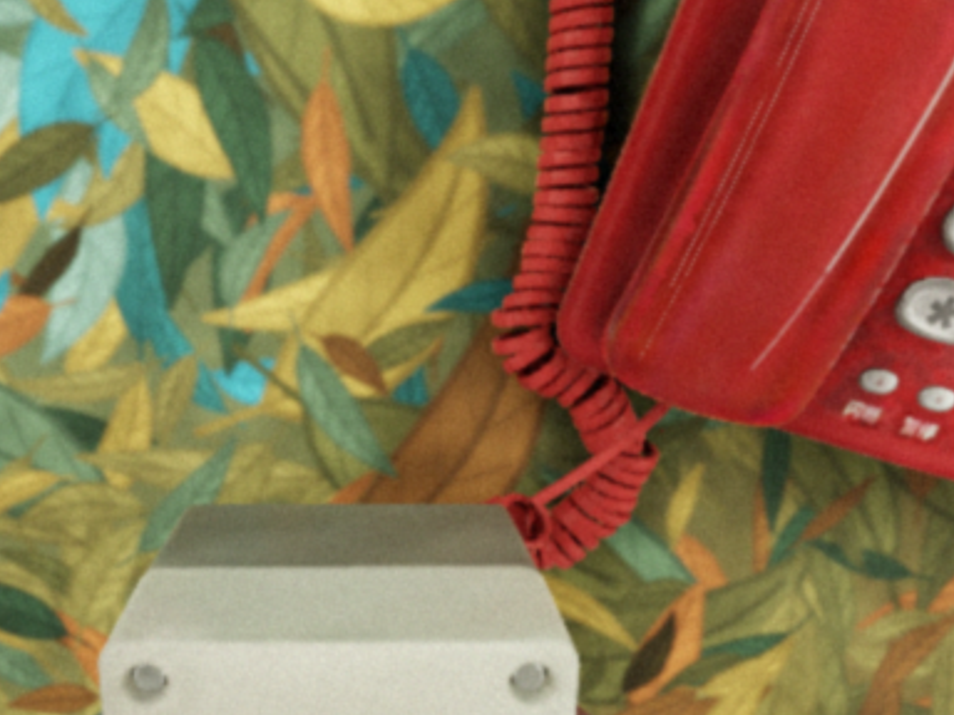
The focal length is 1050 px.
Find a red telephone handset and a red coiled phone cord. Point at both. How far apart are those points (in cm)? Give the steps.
Red telephone handset: at (798, 214), depth ≈ 19.3 cm
Red coiled phone cord: at (552, 373), depth ≈ 25.6 cm
Offset in the image plane ≈ 4.0 cm
Depth offset = 25.6 − 19.3 = 6.3 cm
Distance = √(offset in the image plane² + depth offset²) = √(4.0² + 6.3²) = 7.5 cm
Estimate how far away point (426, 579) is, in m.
0.188
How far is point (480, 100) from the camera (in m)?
0.255
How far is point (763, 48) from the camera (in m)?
0.185
